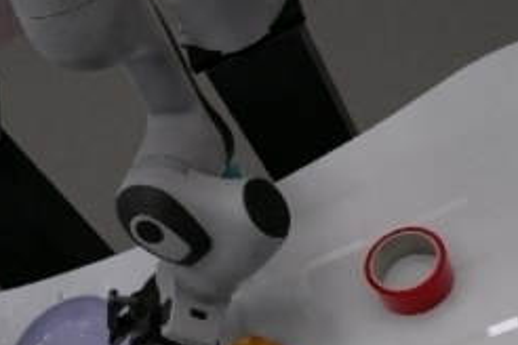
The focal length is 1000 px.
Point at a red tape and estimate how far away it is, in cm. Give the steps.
Location: (403, 236)
Endpoints: (389, 231), (429, 311)
Span in the image = sqrt((429 - 389)^2 + (311 - 231)^2) = 89 px
Real span: about 10.6 cm
Distance = focal length * real span / span in the image = 1000 * 10.6 / 89 = 119.1 cm
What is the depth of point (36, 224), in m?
1.596
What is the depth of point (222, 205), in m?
1.028
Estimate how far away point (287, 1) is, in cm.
137.3
